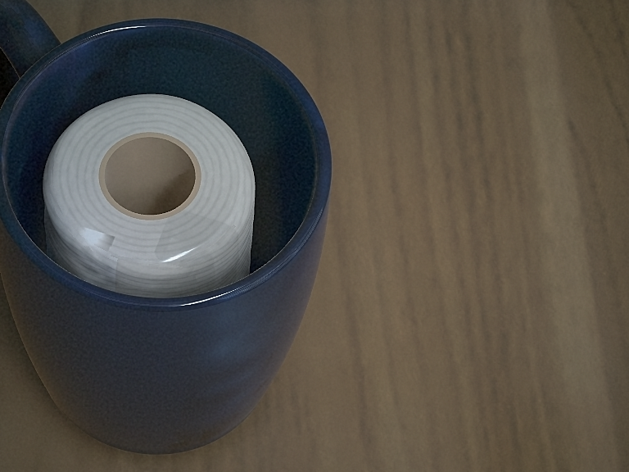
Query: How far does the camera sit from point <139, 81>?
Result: 53.6 centimetres.
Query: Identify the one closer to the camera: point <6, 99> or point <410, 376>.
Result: Point <6, 99>.
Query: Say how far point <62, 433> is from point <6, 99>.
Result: 11.4 centimetres.
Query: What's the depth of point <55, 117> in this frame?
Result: 53.0 centimetres.
